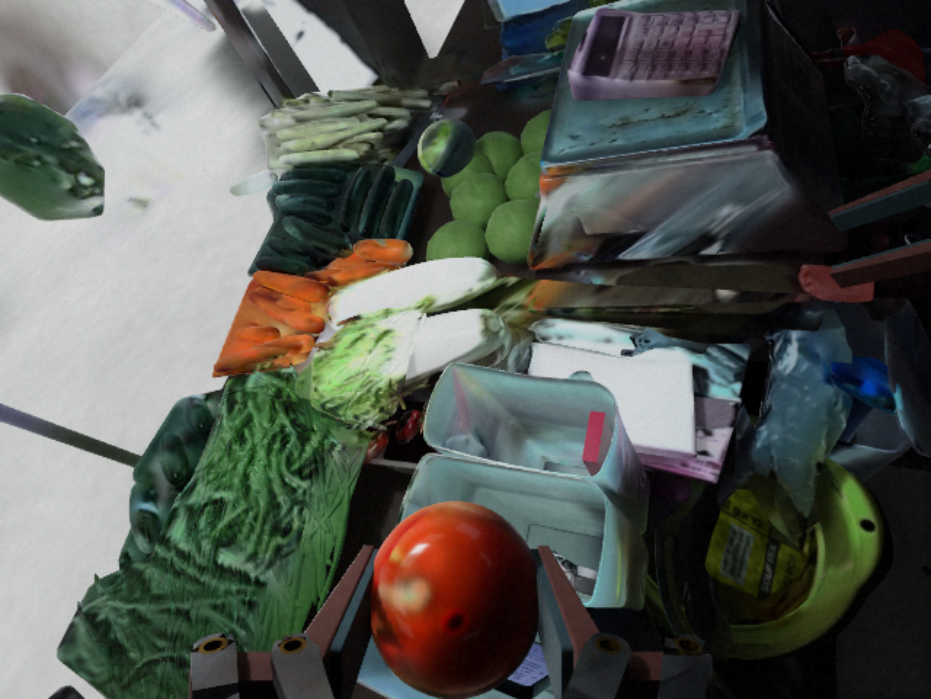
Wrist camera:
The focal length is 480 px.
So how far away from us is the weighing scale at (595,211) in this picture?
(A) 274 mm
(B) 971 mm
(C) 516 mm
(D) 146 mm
(C) 516 mm
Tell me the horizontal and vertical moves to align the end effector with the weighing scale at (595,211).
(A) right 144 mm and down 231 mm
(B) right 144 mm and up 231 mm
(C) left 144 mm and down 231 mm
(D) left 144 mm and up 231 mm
(B) right 144 mm and up 231 mm
